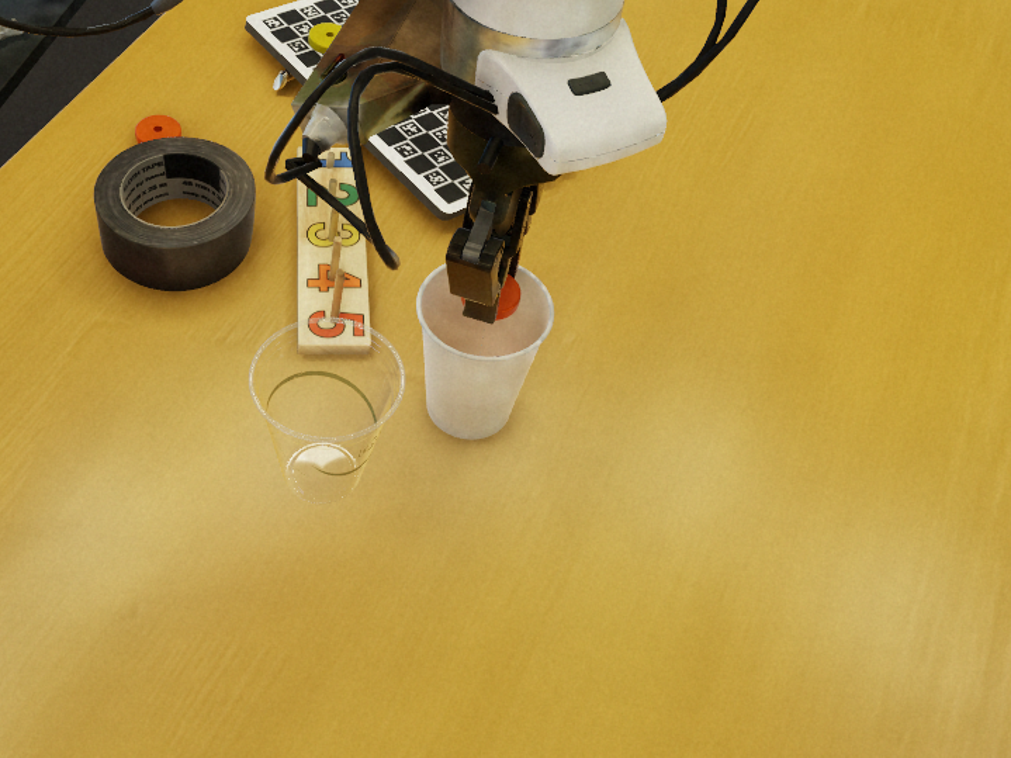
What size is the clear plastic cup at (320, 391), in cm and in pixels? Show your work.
Real span: about 10.5 cm
Edges: (281, 467), (357, 322)
Apparent span = sqrt((357 - 281)^2 + (467 - 322)^2) = 164 px
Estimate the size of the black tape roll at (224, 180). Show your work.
Real span: about 11.5 cm
Edges: (95, 213), (254, 213)
Apparent span = 254 - 95 = 159 px
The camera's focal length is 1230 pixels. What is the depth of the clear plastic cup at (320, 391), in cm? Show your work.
Depth = focal length * real span / apparent span = 1230 * 10.5 / 164 = 78.8 cm
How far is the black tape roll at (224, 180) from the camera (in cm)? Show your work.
Depth = focal length * real span / apparent span = 1230 * 11.5 / 159 = 89.0 cm
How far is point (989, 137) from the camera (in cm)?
110.8
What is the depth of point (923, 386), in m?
0.919
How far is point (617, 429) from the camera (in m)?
0.873
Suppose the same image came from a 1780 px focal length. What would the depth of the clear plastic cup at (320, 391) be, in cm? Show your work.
Depth = focal length * real span / apparent span = 1780 * 10.5 / 164 = 114.0 cm
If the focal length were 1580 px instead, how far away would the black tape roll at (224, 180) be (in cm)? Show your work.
Depth = focal length * real span / apparent span = 1580 * 11.5 / 159 = 114.3 cm
